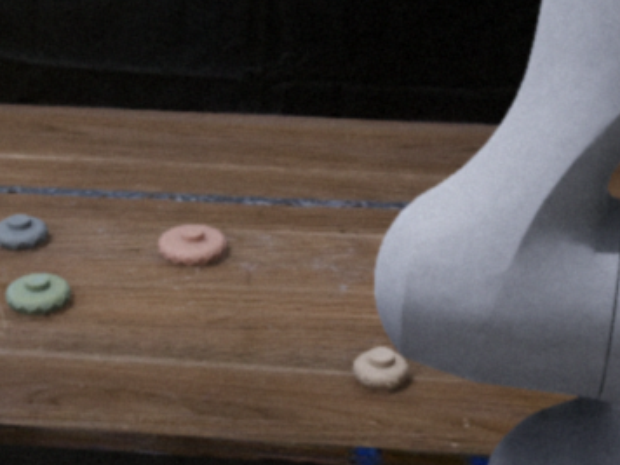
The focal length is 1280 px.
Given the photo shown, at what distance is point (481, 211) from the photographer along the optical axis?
2.183 ft

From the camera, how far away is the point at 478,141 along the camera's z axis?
5.627ft

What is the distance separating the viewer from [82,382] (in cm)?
120.3

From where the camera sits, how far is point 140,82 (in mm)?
1775

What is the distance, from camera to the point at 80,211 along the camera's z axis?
59.60 inches

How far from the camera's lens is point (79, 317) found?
1.304 metres

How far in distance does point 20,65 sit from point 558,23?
4.072 feet

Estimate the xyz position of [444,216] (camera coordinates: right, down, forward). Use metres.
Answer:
(0.071, -0.008, 0.677)

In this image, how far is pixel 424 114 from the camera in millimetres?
1770

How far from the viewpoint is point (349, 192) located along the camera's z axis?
5.161ft

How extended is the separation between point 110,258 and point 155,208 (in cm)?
13.1

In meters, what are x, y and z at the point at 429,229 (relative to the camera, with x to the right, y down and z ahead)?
(0.063, -0.002, 0.677)

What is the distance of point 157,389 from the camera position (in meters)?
1.195

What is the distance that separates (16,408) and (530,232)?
65.9 cm

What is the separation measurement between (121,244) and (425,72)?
0.527 meters

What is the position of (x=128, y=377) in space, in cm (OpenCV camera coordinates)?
(-17.4, 13.8, 121.2)

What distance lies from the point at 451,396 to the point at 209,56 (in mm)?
730

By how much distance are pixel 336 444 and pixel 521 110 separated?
52.7 cm
